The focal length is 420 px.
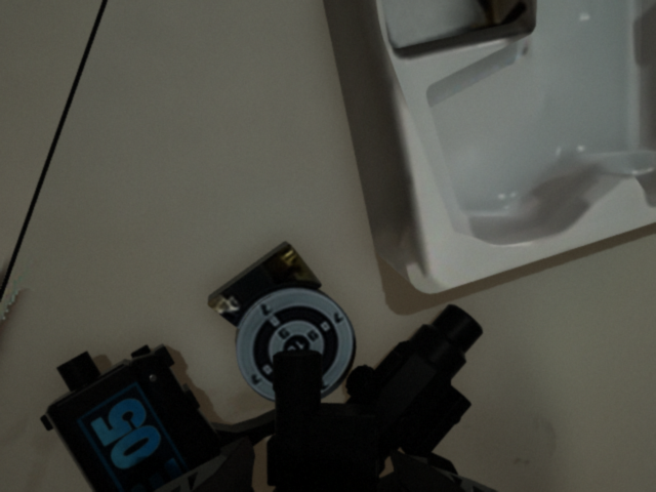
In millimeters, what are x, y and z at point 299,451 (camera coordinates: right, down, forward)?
(-9, 67, 137)

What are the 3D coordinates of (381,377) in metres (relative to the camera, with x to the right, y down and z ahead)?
(0.020, 0.050, 0.158)

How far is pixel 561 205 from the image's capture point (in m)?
0.158

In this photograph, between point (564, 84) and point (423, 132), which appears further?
point (564, 84)

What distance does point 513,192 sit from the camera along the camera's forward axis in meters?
0.166

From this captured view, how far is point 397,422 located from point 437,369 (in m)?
0.024

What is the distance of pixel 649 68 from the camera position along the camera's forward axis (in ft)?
0.547

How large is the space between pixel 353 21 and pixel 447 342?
114mm

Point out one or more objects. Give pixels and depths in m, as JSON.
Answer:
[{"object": "black scope sight", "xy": [426, 392], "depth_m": 0.155}]

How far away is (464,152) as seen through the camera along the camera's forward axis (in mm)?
158

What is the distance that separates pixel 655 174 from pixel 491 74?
0.257 ft

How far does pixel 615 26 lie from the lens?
16.4cm

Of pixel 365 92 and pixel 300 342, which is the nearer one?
pixel 365 92

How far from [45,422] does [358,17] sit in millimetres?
152

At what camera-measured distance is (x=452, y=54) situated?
136 mm

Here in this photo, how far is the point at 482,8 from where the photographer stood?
0.149 meters

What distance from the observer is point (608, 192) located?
14.9cm
